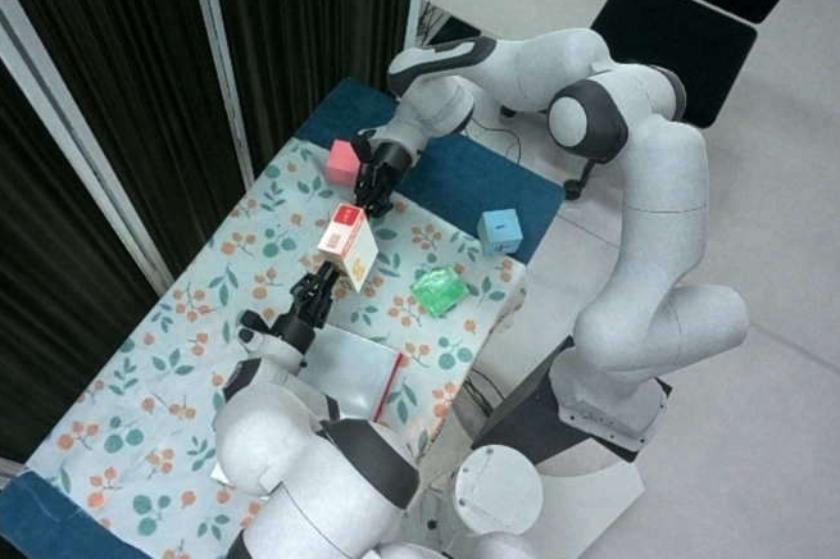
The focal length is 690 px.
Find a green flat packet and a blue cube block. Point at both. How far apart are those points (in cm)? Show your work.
Green flat packet: pixel (437, 291), depth ~ 140.3 cm
Blue cube block: pixel (507, 233), depth ~ 139.3 cm
Difference across the image ~ 18.1 cm
Depth difference = 140.3 - 139.3 = 1.0 cm
Total distance = sqrt(difference across the image**2 + depth difference**2) = sqrt(18.1**2 + 1.0**2) = 18.1 cm
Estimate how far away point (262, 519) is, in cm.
66.9
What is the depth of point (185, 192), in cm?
165.9
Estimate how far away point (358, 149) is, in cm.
135.6
